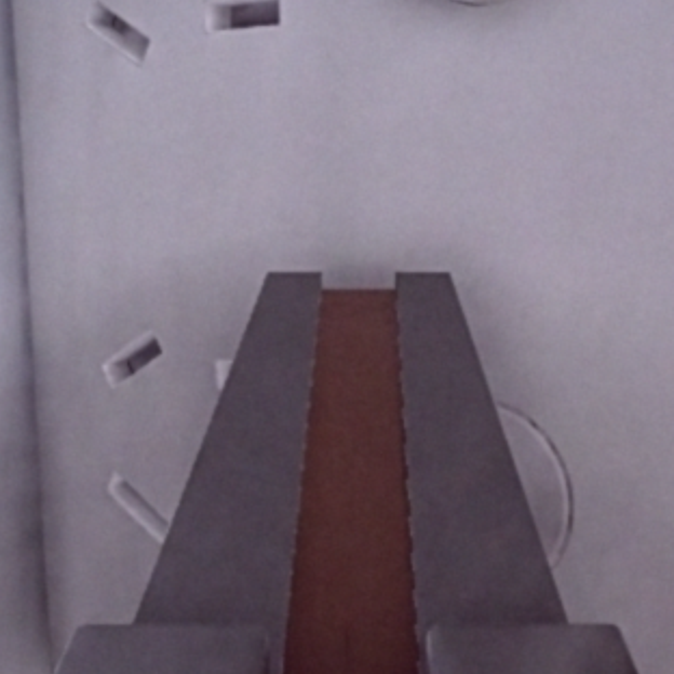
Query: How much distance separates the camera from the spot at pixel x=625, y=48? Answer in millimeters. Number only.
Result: 78
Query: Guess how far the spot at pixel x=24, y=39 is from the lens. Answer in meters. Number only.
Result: 0.113
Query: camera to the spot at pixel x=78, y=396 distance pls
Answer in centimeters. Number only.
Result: 11.4
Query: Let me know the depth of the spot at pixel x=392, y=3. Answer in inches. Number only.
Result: 3.5
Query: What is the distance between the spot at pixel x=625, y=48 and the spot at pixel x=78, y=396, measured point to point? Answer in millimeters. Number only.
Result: 61
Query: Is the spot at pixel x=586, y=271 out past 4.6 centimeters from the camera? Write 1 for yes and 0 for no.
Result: 1
